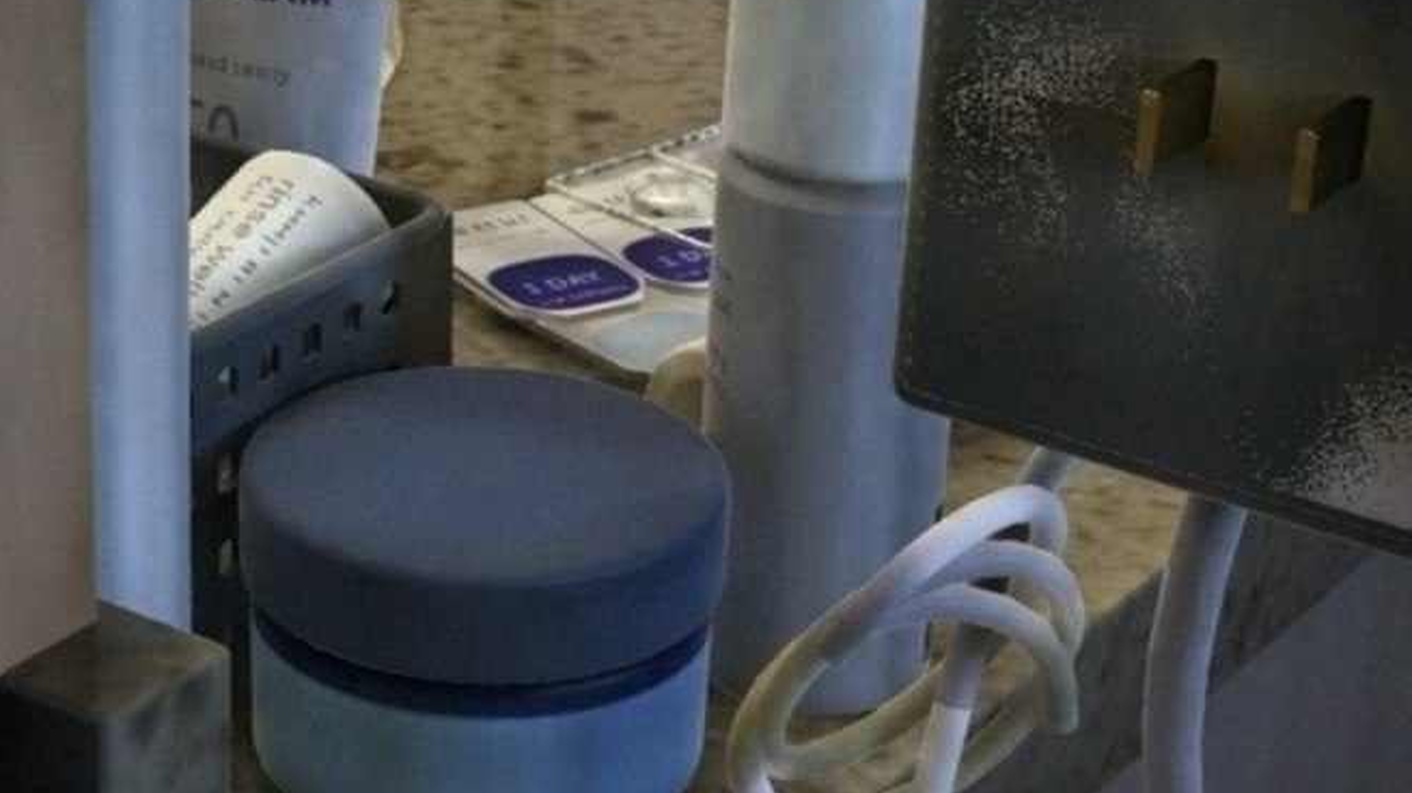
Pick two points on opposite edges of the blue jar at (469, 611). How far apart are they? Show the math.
Physical span ≈ 6.4 cm
Edges: (250, 611), (713, 611)
Span in the image = 713 - 250 = 463 px
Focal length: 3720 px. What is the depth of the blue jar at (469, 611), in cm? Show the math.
Depth = focal length × physical span / span in the image = 3720 × 6.4 / 463 = 51.4 cm
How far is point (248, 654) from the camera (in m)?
0.549
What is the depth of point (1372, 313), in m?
0.283
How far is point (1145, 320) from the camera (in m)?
0.295
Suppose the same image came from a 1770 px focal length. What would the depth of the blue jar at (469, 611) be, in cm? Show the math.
Depth = focal length × physical span / span in the image = 1770 × 6.4 / 463 = 24.5 cm
